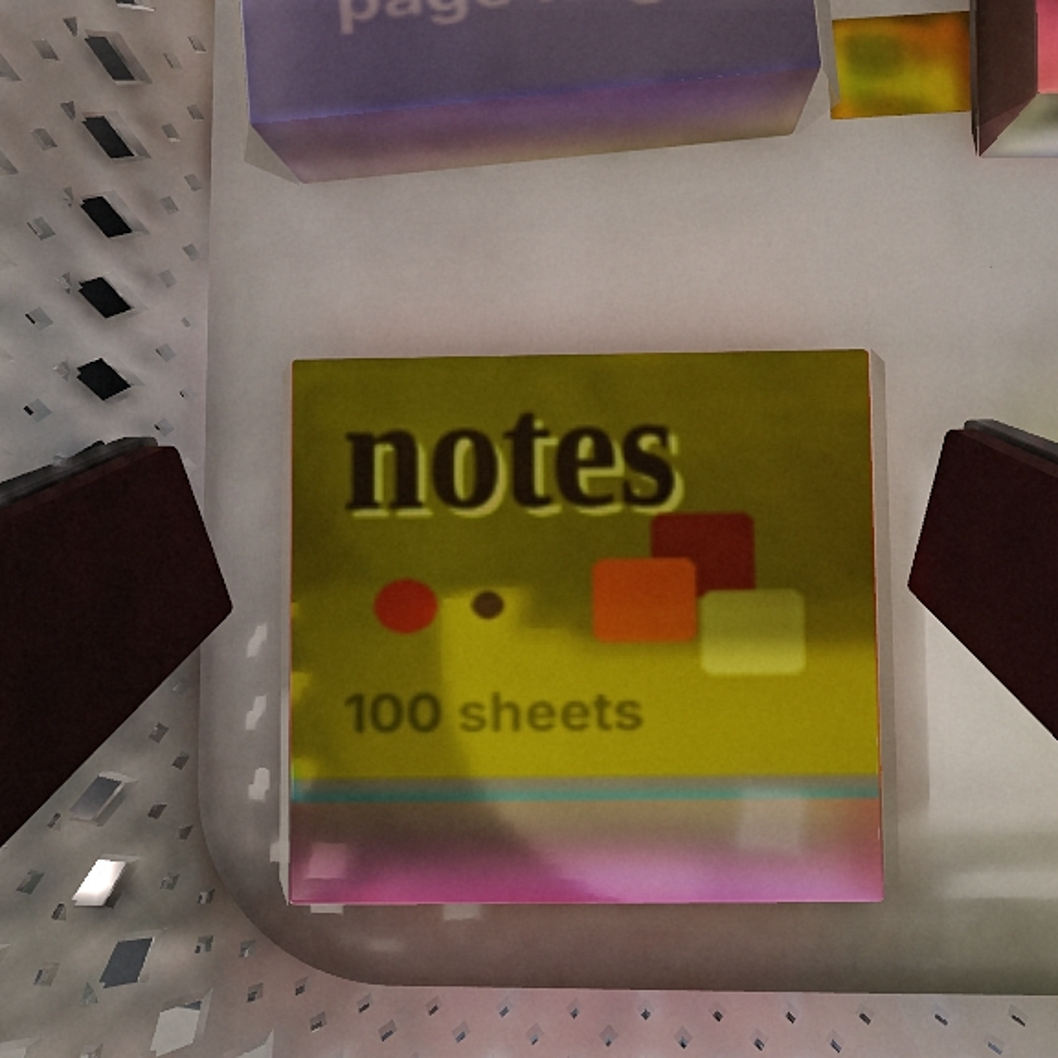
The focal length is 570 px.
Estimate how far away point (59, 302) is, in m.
0.075
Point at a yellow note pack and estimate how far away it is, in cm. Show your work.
Position in the image: (724, 632)
Endpoints: (281, 629), (892, 625)
Size in pixels = sqrt((892 - 281)**2 + (629 - 625)**2) = 611 px
Physical size ~ 8.4 cm
Depth = focal length * physical size / size in pixels = 570 * 8.4 / 611 = 7.8 cm
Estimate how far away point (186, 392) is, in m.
0.091
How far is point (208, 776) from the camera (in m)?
0.092
